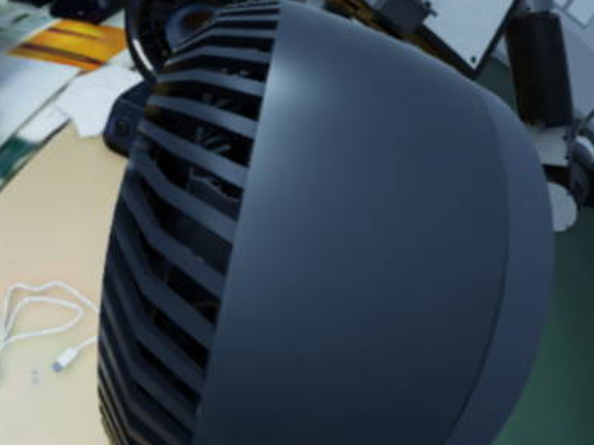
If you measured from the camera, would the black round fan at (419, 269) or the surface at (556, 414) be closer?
The black round fan at (419, 269), I think.
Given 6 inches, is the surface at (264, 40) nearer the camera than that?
Yes.
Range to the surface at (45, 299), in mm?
316 millimeters or so.
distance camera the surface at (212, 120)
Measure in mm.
It's roughly 71 millimeters from the lens.
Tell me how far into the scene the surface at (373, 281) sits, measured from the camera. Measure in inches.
The camera is 2.8 inches from the surface at (373, 281).
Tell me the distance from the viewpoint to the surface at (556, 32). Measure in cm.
27.2 centimeters.
